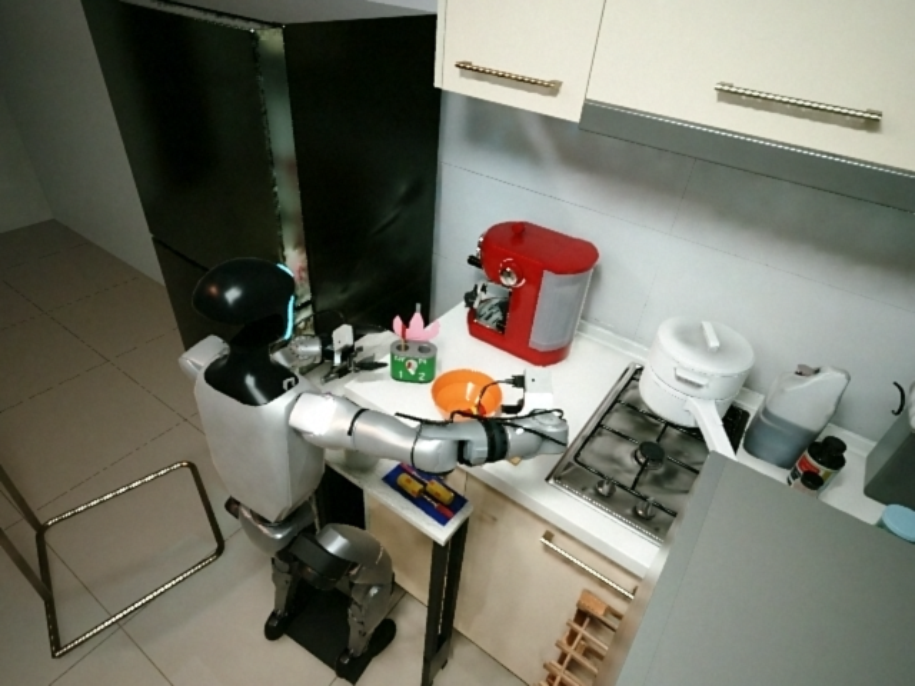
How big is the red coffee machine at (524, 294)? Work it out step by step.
Physical span ≈ 32.5 cm
Opposite edges: (507, 352), (545, 227)
Span in the image = sqrt((545 - 507)^2 + (352 - 227)^2) = 131 px
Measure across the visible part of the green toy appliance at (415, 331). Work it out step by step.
Physical span ≈ 18.6 cm
Opposite edges: (411, 382), (418, 303)
Span in the image = sqrt((418 - 411)^2 + (382 - 303)^2) = 79 px
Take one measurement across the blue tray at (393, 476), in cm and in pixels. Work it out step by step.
Physical span ≈ 17.0 cm
Opposite edges: (393, 467), (456, 513)
Span in the image = sqrt((456 - 393)^2 + (513 - 467)^2) = 78 px
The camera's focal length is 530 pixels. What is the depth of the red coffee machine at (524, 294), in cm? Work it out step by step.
Distance from the camera = focal length * physical span / span in the image = 530 * 32.5 / 131 = 131.5 cm
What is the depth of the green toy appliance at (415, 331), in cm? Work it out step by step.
Distance from the camera = focal length * physical span / span in the image = 530 * 18.6 / 79 = 124.8 cm
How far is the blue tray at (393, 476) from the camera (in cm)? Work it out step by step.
Distance from the camera = focal length * physical span / span in the image = 530 * 17.0 / 78 = 115.5 cm
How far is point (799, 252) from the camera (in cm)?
107.2
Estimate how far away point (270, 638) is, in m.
1.53
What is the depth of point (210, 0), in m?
1.06
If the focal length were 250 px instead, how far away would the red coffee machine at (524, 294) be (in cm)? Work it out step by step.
Distance from the camera = focal length * physical span / span in the image = 250 * 32.5 / 131 = 62.0 cm
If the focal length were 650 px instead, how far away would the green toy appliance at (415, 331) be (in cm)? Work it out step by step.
Distance from the camera = focal length * physical span / span in the image = 650 * 18.6 / 79 = 153.0 cm
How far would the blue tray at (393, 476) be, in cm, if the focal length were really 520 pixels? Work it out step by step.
Distance from the camera = focal length * physical span / span in the image = 520 * 17.0 / 78 = 113.3 cm
